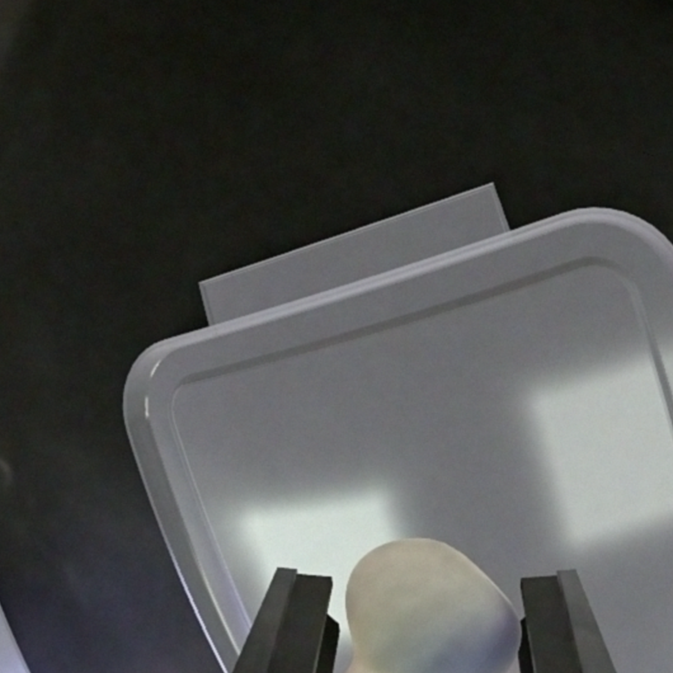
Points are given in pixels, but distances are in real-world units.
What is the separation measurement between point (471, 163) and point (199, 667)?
6.85 inches

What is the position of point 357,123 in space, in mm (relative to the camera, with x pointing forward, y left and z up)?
(138, -4, 51)

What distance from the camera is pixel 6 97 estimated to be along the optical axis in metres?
0.180

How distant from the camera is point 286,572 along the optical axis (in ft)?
0.404

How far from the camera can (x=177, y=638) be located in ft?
0.575

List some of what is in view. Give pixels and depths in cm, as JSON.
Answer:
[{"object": "garlic", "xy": [436, 611], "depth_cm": 10.4}]

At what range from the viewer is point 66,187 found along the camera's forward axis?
171 mm

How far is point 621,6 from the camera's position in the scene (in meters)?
0.113

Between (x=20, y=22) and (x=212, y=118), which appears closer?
(x=212, y=118)

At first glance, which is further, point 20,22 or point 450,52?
point 20,22

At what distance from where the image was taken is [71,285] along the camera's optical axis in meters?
0.173

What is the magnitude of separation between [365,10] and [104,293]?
109 millimetres

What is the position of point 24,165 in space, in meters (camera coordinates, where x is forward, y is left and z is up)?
(0.178, 0.107, 0.050)

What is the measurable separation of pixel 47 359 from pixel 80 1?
0.118 metres

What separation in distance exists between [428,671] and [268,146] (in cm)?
12.5

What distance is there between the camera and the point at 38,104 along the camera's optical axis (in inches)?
6.86

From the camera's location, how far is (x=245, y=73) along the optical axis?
14.7 centimetres
